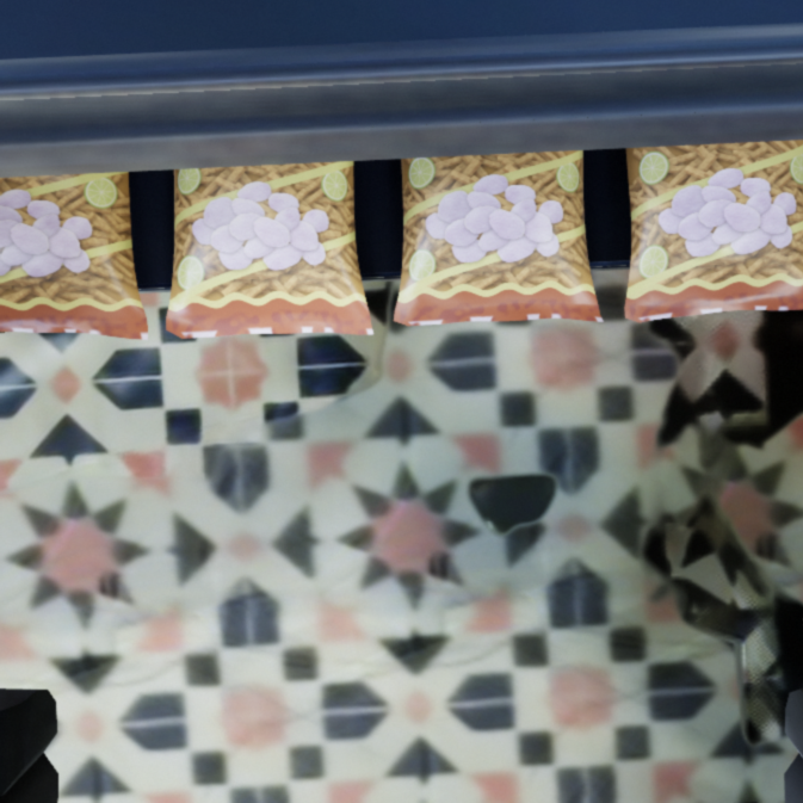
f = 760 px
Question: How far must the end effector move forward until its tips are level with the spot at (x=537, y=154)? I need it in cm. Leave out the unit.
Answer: 39.8

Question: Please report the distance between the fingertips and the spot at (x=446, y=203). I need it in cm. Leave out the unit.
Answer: 41.5

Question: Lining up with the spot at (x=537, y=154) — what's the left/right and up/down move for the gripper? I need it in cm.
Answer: 5.3 right and 15.0 up

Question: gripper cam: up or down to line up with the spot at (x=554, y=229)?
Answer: up

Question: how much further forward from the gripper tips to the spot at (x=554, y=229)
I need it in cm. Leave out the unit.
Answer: 39.9

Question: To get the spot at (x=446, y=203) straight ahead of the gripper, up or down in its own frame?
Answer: up

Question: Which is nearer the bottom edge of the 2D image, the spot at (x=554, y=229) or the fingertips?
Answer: the fingertips

